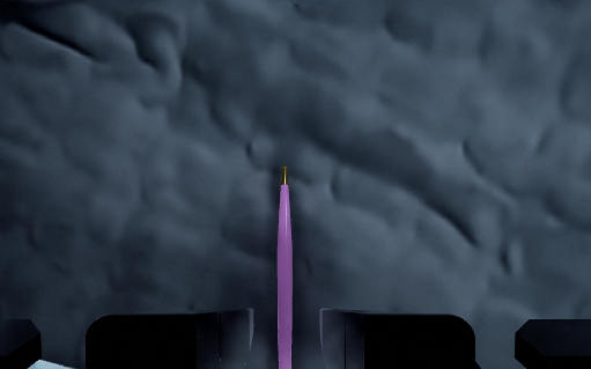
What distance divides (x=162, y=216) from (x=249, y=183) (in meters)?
0.049

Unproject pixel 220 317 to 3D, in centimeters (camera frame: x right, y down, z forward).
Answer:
(-2.3, 4.1, 12.1)

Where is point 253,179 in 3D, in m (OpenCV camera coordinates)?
(-0.021, -0.002, 0.201)

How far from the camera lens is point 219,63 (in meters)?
0.197

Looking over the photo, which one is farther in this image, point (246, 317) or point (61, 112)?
point (61, 112)

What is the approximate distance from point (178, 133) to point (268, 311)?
0.104 metres

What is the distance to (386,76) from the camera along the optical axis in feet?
0.645

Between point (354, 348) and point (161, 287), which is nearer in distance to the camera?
point (354, 348)

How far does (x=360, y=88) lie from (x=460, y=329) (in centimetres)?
13.0

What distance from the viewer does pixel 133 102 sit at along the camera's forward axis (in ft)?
0.647

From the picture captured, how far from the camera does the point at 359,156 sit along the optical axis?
0.198m

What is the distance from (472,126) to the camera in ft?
0.642

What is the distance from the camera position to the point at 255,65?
197mm

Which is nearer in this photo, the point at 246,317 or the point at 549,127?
the point at 246,317

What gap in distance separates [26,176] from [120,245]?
0.196 ft

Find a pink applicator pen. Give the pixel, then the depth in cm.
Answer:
(282, 257), 19.0 cm

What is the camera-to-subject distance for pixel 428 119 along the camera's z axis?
0.196 m

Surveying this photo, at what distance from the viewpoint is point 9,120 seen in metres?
0.197
